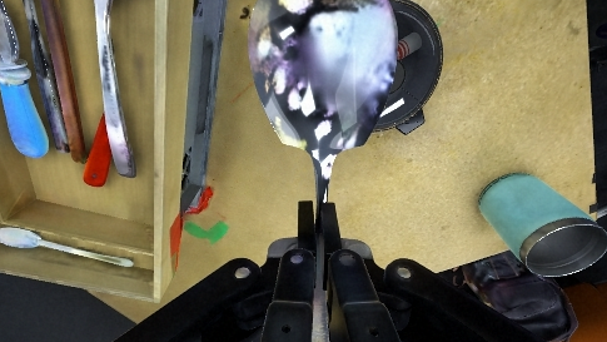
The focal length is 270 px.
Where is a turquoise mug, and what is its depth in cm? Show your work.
Position in the image: (577, 239)
Opposite edges: (515, 255), (564, 197)
Span in the image = sqrt((564 - 515)**2 + (255 - 197)**2) = 76 px
Physical span ~ 9.1 cm
Depth = focal length * physical span / span in the image = 270 * 9.1 / 76 = 32.3 cm
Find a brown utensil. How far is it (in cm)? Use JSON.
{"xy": [69, 118], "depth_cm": 23.4}
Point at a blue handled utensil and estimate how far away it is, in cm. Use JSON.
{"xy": [16, 102], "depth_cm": 21.7}
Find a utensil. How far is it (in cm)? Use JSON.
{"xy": [0, 233], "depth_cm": 30.8}
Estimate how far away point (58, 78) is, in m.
0.22
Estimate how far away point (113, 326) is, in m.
0.61
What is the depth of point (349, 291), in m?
0.08
